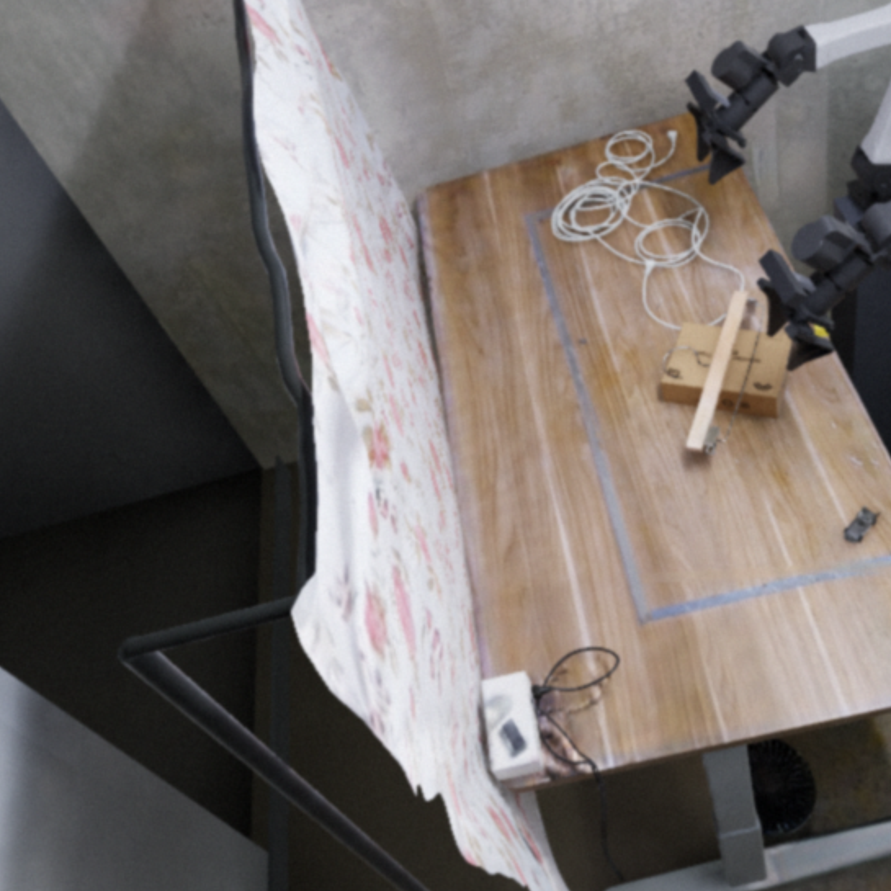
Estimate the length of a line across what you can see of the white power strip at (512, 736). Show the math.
True size ≈ 14.5 cm
Opposite edges: (504, 675), (518, 776)
Size in pixels = √((518 - 504)² + (776 - 675)²) = 102 px
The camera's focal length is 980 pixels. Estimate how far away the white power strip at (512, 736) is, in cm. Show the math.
Depth = focal length × true size / size in pixels = 980 × 14.5 / 102 = 139.3 cm
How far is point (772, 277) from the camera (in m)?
1.407
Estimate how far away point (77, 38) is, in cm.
204.5
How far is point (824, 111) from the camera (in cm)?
242.3
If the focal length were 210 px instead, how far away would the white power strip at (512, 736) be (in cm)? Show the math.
Depth = focal length × true size / size in pixels = 210 × 14.5 / 102 = 29.9 cm
